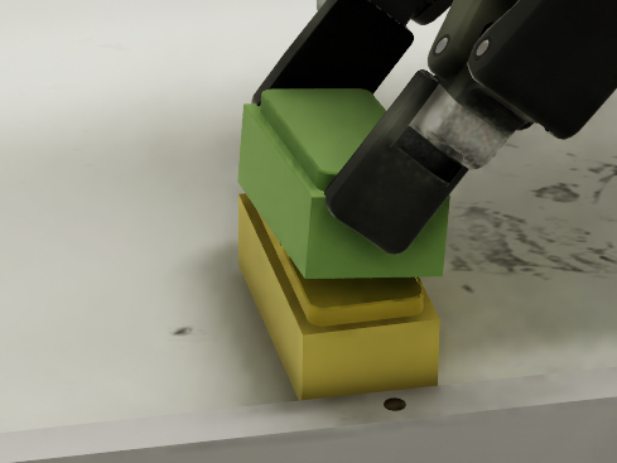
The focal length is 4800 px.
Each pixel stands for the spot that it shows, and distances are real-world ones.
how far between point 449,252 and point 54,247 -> 0.094m
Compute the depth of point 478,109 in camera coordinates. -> 1.042m
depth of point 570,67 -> 1.026m
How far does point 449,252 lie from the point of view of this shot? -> 1.141m
